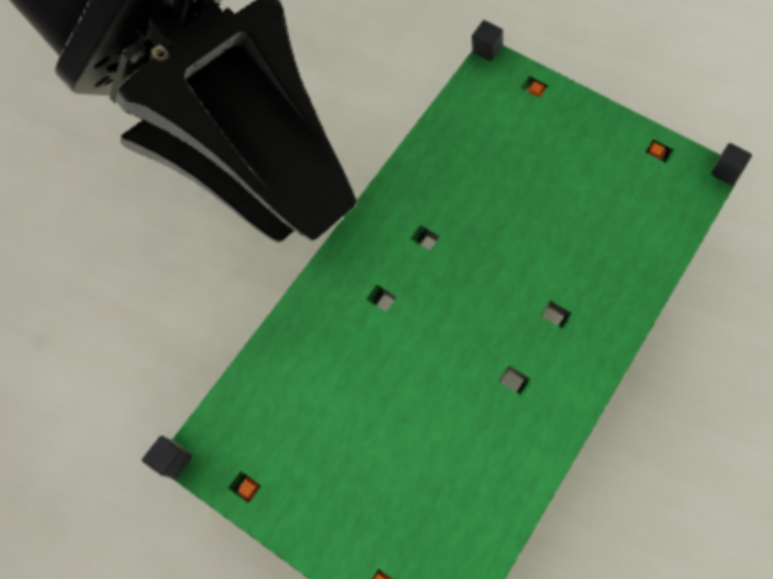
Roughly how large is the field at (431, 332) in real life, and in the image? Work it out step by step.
True size ≈ 20.5 cm
Endpoints: (294, 568), (577, 83)
Apparent size = √((577 − 294)² + (568 − 83)²) = 562 px
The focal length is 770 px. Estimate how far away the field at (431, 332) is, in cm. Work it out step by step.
Distance = focal length × true size / apparent size = 770 × 20.5 / 562 = 28.1 cm
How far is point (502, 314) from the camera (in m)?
0.27
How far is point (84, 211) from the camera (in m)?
0.37
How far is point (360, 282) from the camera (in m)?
0.28
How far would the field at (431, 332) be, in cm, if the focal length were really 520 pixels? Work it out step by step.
Distance = focal length × true size / apparent size = 520 × 20.5 / 562 = 19.0 cm
